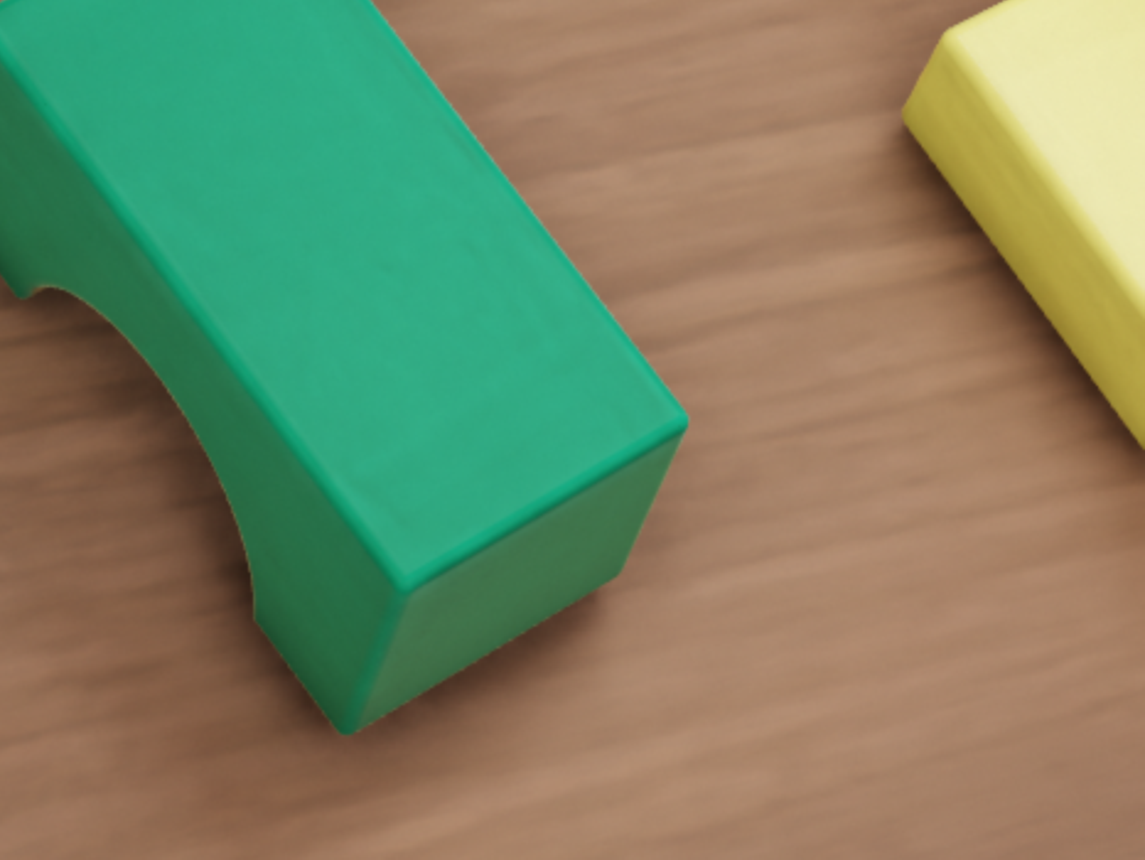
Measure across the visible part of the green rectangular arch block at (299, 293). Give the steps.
Real span ≈ 3.2 cm
Opposite edges: (168, 390), (488, 154)
Apparent span = √((488 − 168)² + (390 − 154)²) = 398 px
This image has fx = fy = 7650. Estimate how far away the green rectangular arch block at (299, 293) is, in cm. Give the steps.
Depth = focal length × real span ÷ apparent span = 7650 × 3.2 ÷ 398 = 61.5 cm
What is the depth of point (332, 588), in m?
0.605
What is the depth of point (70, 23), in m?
0.612
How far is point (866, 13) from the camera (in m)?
0.662
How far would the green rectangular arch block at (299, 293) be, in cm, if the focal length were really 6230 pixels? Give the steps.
Depth = focal length × real span ÷ apparent span = 6230 × 3.2 ÷ 398 = 50.1 cm
